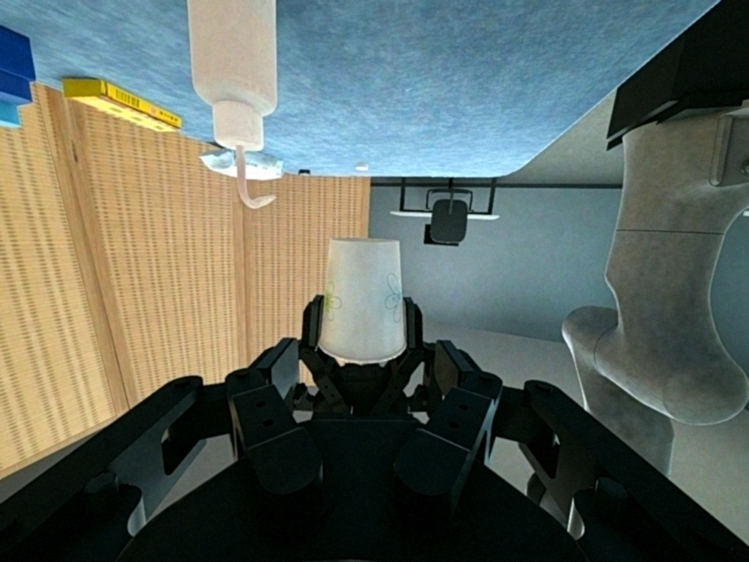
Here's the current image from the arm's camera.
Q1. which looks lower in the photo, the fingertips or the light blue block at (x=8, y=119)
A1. the fingertips

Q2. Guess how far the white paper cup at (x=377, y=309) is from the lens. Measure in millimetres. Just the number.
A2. 185

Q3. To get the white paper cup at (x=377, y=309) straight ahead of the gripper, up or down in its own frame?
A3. up

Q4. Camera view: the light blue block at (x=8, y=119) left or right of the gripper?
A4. left

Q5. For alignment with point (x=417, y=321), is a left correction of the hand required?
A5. no

